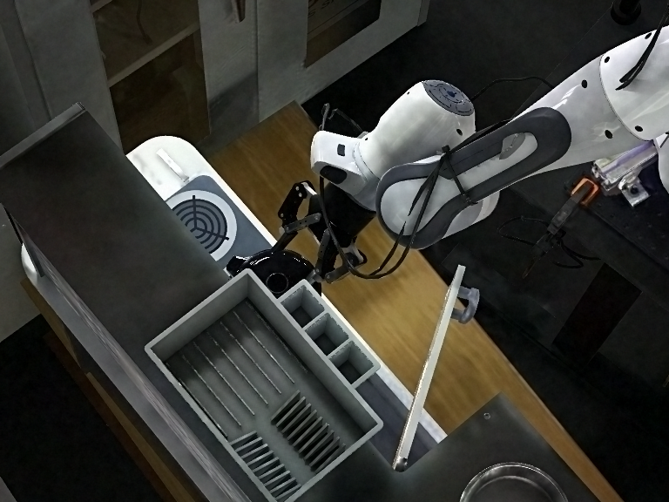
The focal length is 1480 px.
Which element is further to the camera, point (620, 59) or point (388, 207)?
point (388, 207)

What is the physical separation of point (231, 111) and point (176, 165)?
78.0cm

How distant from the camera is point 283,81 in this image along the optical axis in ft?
9.741

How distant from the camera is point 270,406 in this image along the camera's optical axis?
1.657 meters

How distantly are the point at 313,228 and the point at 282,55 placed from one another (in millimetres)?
998

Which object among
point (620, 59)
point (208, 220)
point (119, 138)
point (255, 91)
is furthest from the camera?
point (255, 91)

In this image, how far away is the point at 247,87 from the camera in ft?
9.434

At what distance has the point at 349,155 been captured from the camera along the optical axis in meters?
1.837

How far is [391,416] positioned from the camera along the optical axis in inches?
81.22

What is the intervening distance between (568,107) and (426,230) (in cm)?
21.6

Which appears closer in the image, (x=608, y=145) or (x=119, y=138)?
(x=608, y=145)

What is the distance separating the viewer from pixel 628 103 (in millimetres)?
1590

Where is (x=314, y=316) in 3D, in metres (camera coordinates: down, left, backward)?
(0.075, 0.022, -1.682)

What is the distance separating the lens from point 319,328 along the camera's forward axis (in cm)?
166.3

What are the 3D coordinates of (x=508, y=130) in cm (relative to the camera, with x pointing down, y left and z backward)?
(-13.4, -19.2, -163.5)

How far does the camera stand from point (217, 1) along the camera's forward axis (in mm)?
2506

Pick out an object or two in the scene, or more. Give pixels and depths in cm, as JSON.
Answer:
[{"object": "microwave door", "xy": [415, 405], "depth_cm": 167.8}, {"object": "grey toy dish drainer", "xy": [274, 407], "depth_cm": 165.6}]

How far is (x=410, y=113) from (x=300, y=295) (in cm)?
26.8
